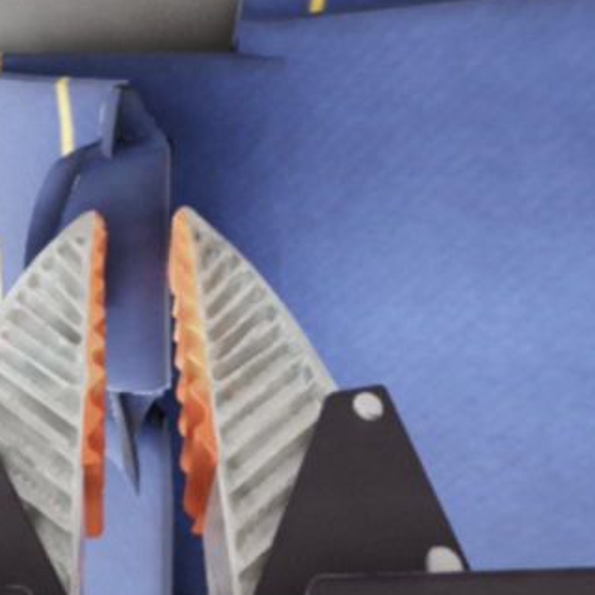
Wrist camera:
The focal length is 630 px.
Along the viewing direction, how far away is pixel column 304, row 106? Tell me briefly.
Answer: Looking through the camera, pixel column 304, row 106 is about 13.1 cm away.
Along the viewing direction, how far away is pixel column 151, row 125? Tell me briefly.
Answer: Looking through the camera, pixel column 151, row 125 is about 10.0 cm away.
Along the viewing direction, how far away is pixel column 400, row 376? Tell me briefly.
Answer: Looking through the camera, pixel column 400, row 376 is about 15.3 cm away.
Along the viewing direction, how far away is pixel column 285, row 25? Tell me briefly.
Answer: Looking through the camera, pixel column 285, row 25 is about 12.4 cm away.
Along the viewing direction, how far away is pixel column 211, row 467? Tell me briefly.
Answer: Looking through the camera, pixel column 211, row 467 is about 7.0 cm away.
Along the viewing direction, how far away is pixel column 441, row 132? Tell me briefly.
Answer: Looking through the camera, pixel column 441, row 132 is about 13.0 cm away.
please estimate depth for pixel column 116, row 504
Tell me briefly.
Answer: The camera is separated from pixel column 116, row 504 by 15.0 cm.
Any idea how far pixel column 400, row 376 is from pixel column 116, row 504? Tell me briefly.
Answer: Measured in 3D, the distance from pixel column 400, row 376 to pixel column 116, row 504 is 7.0 cm.
